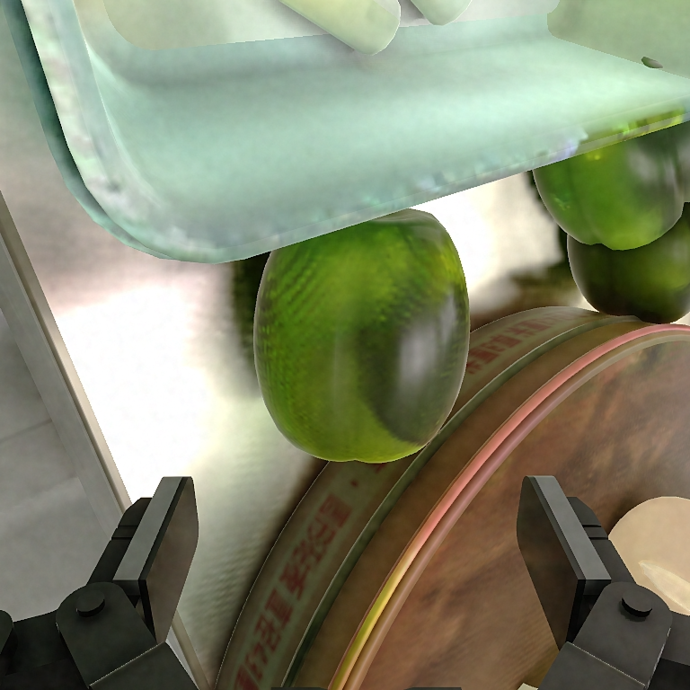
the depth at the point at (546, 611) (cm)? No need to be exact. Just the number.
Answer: 13
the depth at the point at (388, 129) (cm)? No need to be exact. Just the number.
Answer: 19
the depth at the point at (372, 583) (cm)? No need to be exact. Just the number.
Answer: 25
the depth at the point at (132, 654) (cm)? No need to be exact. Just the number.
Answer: 10
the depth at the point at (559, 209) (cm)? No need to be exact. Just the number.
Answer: 33
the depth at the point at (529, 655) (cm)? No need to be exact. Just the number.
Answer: 32
